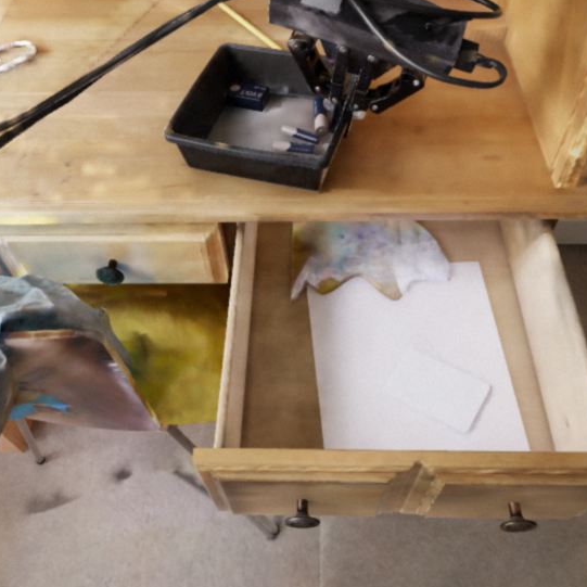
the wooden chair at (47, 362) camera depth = 502 millimetres.
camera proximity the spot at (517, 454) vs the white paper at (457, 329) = The spot at (517, 454).
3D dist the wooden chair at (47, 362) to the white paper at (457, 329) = 432 millimetres.
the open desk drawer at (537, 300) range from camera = 625 millimetres.
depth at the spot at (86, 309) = 574 millimetres.
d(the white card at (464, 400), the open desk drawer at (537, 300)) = 136 millimetres.
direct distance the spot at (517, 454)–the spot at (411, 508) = 138 millimetres.
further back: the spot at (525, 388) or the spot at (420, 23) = The spot at (525, 388).
